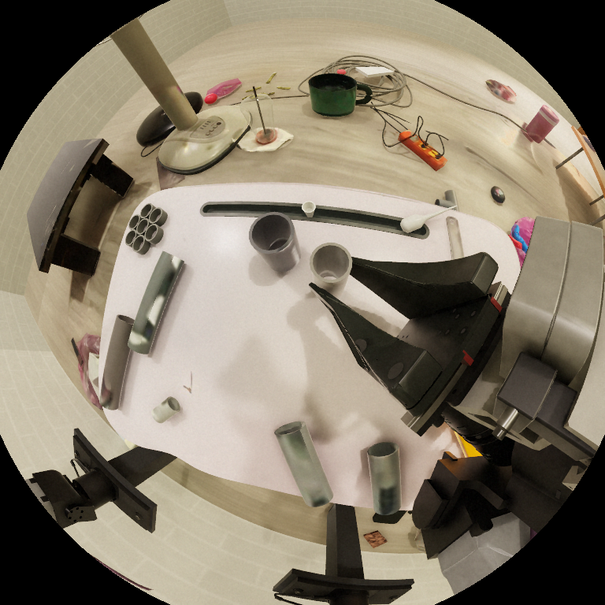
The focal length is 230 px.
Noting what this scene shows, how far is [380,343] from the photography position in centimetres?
10.4

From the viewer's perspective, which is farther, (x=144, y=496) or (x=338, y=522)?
(x=338, y=522)

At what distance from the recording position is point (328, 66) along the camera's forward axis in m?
0.603

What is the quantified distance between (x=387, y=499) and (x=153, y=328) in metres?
0.325

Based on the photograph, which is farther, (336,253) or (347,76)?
(347,76)

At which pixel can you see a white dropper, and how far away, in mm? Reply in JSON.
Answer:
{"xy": [413, 224], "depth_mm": 221}

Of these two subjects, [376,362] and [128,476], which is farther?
[128,476]

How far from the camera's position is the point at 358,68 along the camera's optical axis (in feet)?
1.825

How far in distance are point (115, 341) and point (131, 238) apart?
0.524ft

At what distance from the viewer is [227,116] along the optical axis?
0.553 metres

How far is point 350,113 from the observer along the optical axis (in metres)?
0.564

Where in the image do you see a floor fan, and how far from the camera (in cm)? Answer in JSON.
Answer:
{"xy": [192, 140], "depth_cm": 53.9}

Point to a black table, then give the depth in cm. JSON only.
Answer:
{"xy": [61, 248], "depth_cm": 42.5}

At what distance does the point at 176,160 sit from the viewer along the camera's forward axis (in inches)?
22.09

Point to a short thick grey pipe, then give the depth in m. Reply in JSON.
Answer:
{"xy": [260, 236], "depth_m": 0.213}

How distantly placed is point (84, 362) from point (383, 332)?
95.0cm

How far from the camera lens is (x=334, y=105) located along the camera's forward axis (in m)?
0.521

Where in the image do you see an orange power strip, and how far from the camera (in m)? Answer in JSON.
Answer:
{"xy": [428, 154], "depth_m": 0.495}

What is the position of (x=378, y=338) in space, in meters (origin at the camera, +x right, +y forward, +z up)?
(0.038, 0.108, -0.018)

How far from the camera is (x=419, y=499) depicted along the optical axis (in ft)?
0.354

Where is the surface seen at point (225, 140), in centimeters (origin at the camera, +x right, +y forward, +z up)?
(-24.1, 55.9, 50.8)

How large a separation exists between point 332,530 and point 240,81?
1.591 meters
